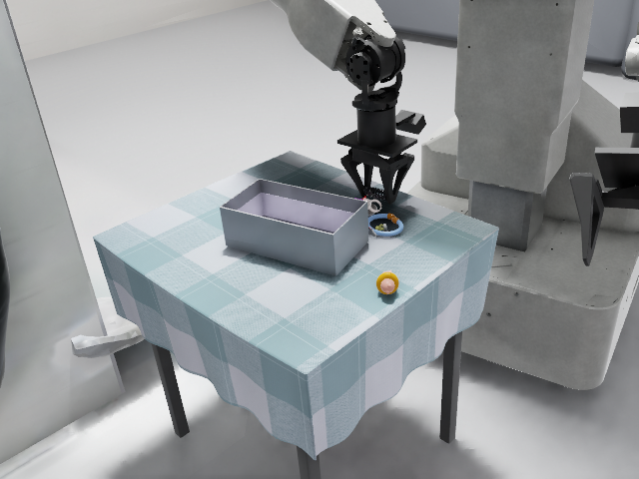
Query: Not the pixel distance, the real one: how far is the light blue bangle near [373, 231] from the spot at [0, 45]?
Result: 60.7 cm
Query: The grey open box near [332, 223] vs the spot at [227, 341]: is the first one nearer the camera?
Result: No
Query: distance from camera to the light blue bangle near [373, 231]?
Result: 92.5 cm
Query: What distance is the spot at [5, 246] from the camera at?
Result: 103.1 cm
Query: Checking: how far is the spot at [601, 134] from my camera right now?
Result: 124.3 cm
